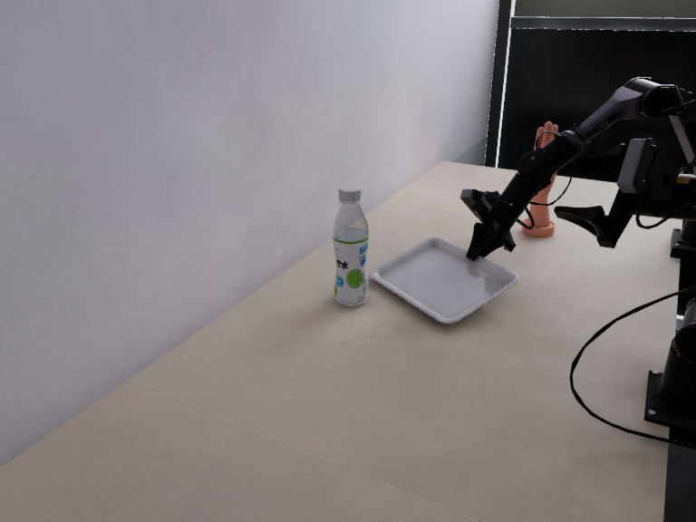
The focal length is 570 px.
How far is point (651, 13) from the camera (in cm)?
204.7
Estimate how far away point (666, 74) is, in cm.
207.9
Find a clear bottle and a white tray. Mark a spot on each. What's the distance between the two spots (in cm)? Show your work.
Clear bottle: at (356, 247), depth: about 104.3 cm
White tray: at (461, 292), depth: about 109.9 cm
Offset in the image plane: about 22.0 cm
Depth offset = 109.9 - 104.3 = 5.6 cm
Total distance = sqrt(offset in the image plane^2 + depth offset^2) = sqrt(22.0^2 + 5.6^2) = 22.7 cm
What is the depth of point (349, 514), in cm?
66.1
